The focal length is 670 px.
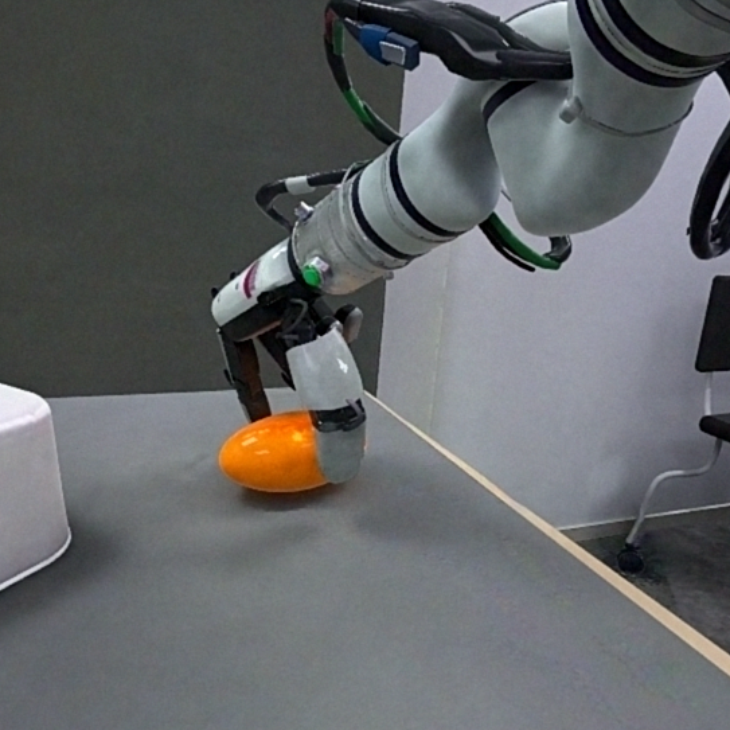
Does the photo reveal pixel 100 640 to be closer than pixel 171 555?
Yes

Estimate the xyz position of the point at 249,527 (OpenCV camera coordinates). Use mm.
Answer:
(-77, 108, 444)

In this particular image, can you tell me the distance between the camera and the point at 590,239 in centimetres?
179.3

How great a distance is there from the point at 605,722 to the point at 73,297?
2.311 feet

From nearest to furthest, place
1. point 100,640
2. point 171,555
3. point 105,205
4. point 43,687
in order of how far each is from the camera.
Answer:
point 43,687 → point 100,640 → point 171,555 → point 105,205

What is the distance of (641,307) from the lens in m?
1.924

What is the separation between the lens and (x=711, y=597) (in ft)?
5.951

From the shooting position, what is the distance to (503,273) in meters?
1.717

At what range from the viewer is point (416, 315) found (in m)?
1.654

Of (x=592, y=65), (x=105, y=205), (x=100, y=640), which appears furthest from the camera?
(x=105, y=205)

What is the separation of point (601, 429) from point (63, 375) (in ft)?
5.282

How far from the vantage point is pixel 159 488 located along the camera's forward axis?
0.489 metres

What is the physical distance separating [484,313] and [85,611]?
4.846ft

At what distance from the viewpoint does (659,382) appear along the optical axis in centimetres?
203.0

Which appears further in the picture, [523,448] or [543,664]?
[523,448]

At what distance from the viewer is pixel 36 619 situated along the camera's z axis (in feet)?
1.110

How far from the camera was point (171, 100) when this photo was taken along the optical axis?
774 mm

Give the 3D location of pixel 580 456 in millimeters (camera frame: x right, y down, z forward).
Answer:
(645, 274, 1987)

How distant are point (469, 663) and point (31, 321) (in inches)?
25.67

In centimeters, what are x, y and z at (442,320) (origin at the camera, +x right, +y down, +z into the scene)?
(19.8, -11.3, 168.7)

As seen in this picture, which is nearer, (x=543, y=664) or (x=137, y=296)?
(x=543, y=664)

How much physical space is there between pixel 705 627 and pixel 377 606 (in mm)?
1653

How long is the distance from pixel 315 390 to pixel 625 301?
1683 millimetres
